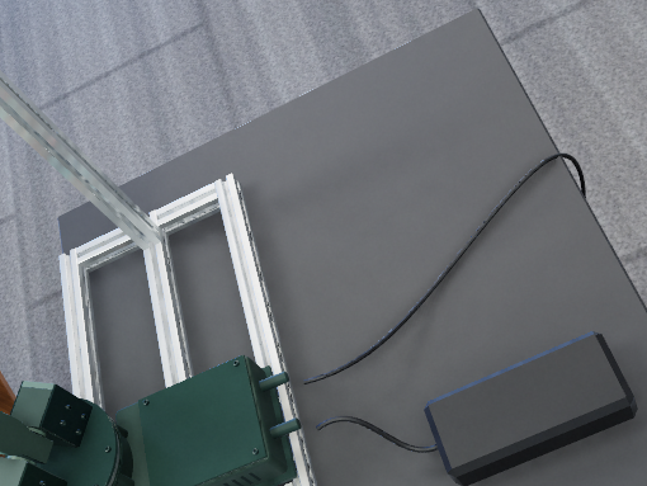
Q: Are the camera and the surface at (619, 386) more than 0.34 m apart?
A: Yep
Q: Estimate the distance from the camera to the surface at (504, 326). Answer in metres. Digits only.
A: 0.760
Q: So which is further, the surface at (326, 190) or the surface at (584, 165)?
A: surface at (584, 165)
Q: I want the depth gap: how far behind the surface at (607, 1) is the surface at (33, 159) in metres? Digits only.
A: 0.354
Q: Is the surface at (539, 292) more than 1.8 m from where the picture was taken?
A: Nope
